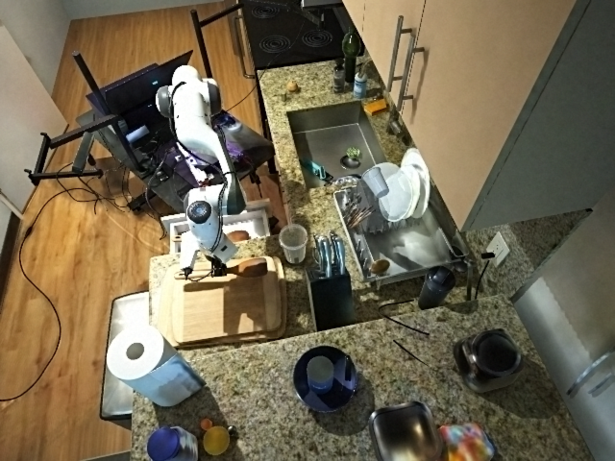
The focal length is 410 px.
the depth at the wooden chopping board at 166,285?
1.48 meters
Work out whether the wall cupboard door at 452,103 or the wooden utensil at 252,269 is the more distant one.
the wooden utensil
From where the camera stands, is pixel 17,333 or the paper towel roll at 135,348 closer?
the paper towel roll at 135,348
